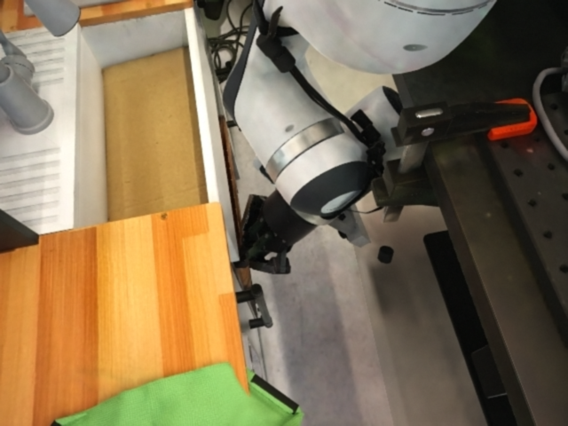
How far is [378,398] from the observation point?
3.094 ft

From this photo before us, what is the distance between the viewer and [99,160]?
638 mm

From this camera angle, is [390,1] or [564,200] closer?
[390,1]

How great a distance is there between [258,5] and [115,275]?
0.972ft

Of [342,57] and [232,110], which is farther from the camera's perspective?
[232,110]

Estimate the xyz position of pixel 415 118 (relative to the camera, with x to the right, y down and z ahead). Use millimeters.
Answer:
(93, -67, 329)

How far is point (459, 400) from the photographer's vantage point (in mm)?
934

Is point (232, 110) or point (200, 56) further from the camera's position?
point (200, 56)

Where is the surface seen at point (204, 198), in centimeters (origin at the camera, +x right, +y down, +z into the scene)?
(-10.3, -1.9, 60.5)

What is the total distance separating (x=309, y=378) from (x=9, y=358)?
0.642 m

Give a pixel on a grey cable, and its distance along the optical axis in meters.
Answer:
(539, 82), 0.372 meters

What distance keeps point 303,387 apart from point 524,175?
2.435 ft

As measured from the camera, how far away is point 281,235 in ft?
2.008

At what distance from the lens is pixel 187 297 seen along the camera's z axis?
0.464 metres

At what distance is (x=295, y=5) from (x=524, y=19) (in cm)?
25.9

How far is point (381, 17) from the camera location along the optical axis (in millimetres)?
228

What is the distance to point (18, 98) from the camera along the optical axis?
52.0 centimetres

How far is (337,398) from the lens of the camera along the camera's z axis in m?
0.946
